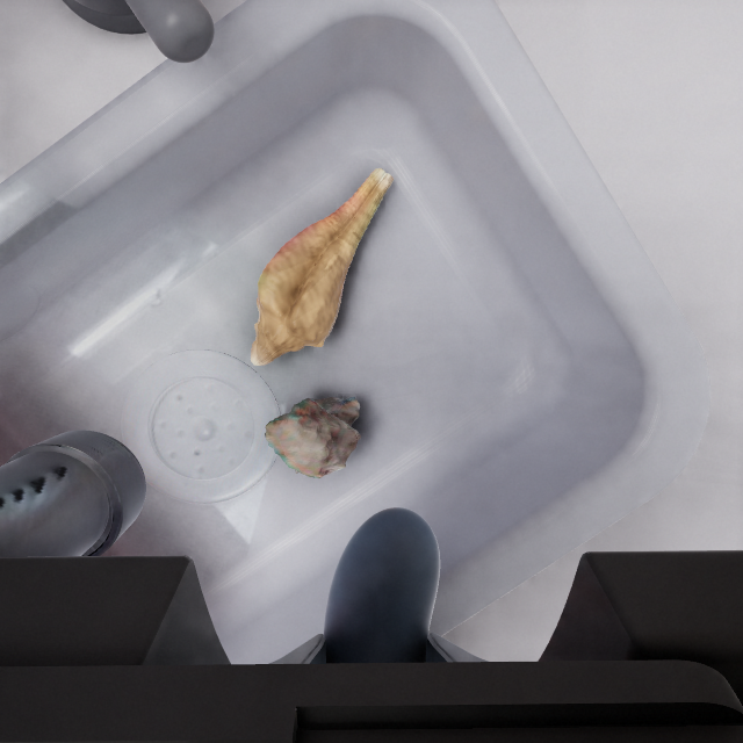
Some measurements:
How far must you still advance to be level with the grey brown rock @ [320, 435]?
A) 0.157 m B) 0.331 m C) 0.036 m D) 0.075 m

D

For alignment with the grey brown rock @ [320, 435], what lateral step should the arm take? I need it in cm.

1.8 cm left.

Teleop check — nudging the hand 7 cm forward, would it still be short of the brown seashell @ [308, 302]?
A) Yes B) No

A

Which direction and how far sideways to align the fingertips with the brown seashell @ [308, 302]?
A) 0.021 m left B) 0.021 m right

A

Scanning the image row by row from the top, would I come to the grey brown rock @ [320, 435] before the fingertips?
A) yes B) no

A

